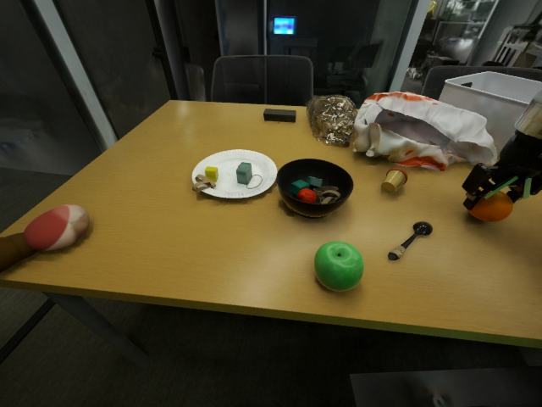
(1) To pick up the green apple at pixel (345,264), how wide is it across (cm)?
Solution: 7.6 cm
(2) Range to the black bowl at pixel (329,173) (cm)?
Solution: 58.8 cm
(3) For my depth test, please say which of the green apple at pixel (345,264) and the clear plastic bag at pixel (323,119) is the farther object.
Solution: The clear plastic bag
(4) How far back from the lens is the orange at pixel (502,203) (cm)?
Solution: 47.1 cm
